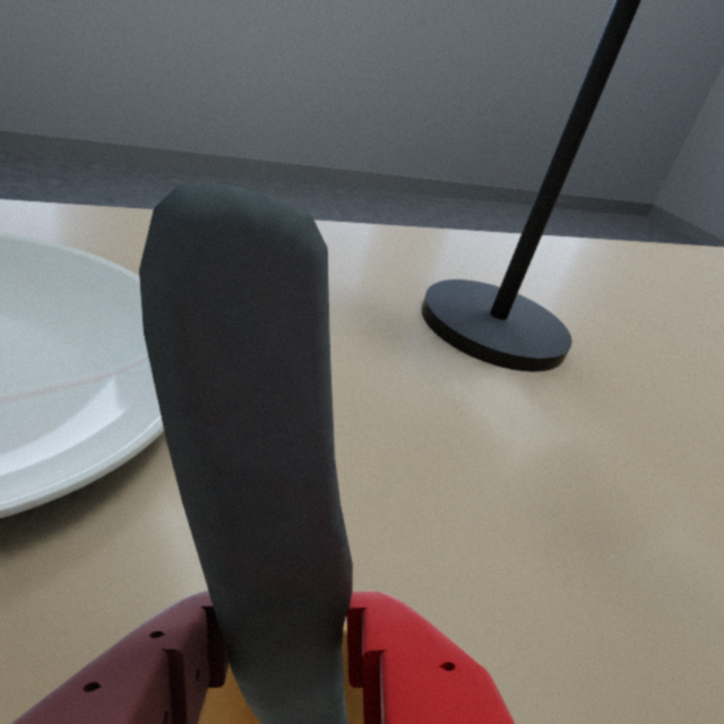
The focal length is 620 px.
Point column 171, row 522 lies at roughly 0.22 m from the camera.
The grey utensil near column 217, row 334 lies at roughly 0.05 m from the camera.
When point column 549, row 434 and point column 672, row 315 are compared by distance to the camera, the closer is point column 549, row 434.
